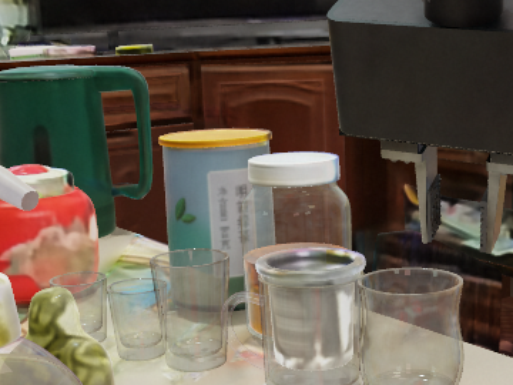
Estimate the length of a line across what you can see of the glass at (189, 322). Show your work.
Actual size: about 9.7 cm
Edge pixels: (189, 249), (189, 371)
Size in pixels = 371 - 249 = 122 px
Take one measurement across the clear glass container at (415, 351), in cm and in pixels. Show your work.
Actual size: about 6.7 cm
Edge pixels: (359, 338), (461, 338)
Size in pixels = 461 - 359 = 102 px
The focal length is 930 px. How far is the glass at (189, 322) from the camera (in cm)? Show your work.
Distance from the camera = focal length * actual size / size in pixels = 930 * 9.7 / 122 = 73.9 cm
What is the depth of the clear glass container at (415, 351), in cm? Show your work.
Distance from the camera = focal length * actual size / size in pixels = 930 * 6.7 / 102 = 61.1 cm
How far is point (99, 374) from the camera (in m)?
0.53
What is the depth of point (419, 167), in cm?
55.7
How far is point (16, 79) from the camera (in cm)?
112.1
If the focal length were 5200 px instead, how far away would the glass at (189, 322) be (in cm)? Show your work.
Distance from the camera = focal length * actual size / size in pixels = 5200 * 9.7 / 122 = 413.4 cm
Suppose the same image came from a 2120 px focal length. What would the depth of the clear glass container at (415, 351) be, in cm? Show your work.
Distance from the camera = focal length * actual size / size in pixels = 2120 * 6.7 / 102 = 139.3 cm
